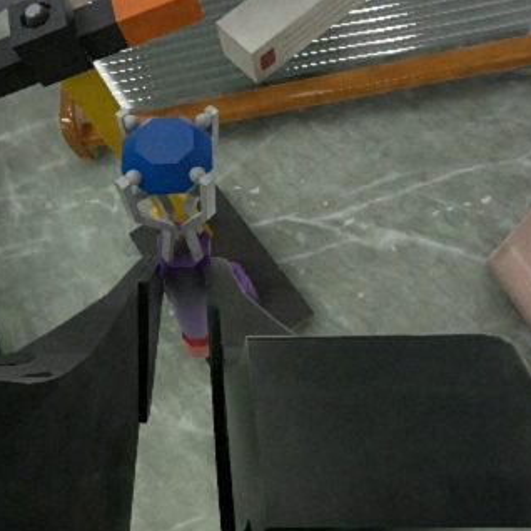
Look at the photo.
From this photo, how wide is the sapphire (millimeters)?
~17 mm
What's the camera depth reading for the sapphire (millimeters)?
~91 mm
